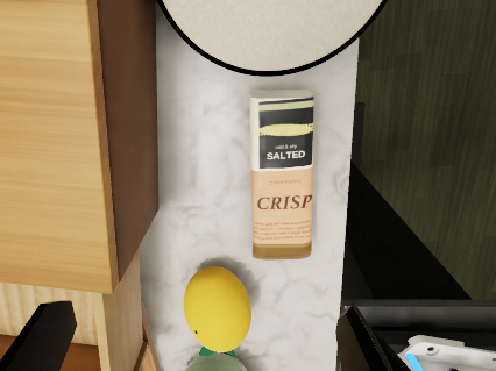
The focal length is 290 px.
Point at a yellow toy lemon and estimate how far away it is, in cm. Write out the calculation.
Pixel: (229, 319)
Opposite edges: (184, 311), (251, 311)
Span in pixels = 251 − 184 = 67 px
Physical span ≈ 7.7 cm
Depth = focal length × physical span ÷ span in pixels = 290 × 7.7 ÷ 67 = 33.3 cm
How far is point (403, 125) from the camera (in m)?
1.188
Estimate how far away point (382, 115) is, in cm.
118.1
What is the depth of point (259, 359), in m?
0.425
